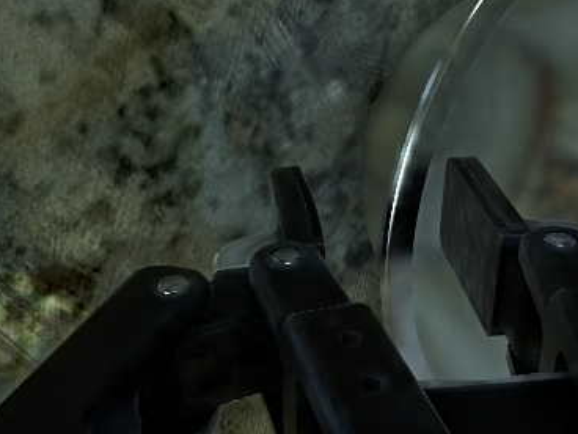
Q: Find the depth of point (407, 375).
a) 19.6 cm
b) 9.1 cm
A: b
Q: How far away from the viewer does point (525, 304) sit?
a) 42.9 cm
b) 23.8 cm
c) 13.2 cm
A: c
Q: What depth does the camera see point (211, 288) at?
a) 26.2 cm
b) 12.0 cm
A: b
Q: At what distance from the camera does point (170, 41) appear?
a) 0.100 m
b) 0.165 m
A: b
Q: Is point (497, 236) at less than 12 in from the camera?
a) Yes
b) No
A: a
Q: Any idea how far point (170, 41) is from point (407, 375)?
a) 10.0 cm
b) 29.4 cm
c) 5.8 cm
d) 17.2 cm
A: a
